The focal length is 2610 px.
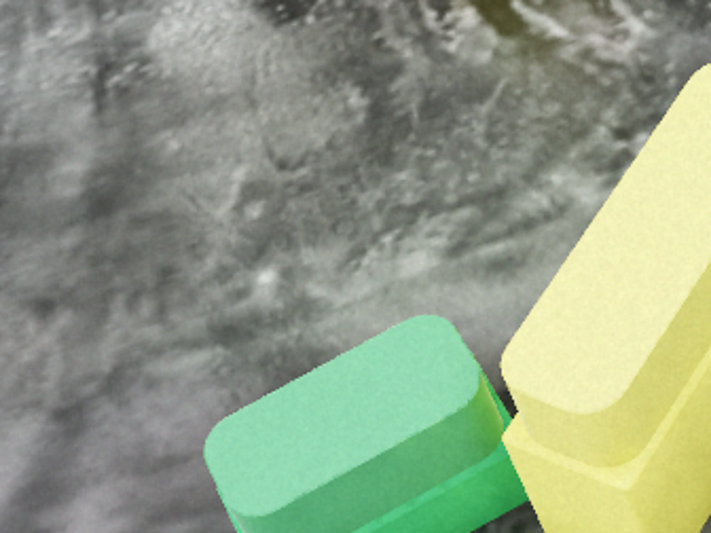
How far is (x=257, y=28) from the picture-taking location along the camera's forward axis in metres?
0.685

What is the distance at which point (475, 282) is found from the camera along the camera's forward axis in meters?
0.611

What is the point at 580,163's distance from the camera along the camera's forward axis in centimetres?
62.3

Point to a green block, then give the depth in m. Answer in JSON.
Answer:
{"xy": [282, 462], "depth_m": 0.547}

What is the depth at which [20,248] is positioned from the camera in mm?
662

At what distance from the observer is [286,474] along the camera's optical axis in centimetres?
54.5

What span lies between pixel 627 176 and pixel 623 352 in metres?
0.045

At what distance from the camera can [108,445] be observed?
2.015 ft

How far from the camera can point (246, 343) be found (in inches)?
24.43

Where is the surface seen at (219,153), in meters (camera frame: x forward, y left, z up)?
(0.661, 0.035, 0.029)

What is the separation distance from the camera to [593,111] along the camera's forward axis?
0.632 m

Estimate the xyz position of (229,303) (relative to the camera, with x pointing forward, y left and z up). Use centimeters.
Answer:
(63.0, 3.0, -0.9)
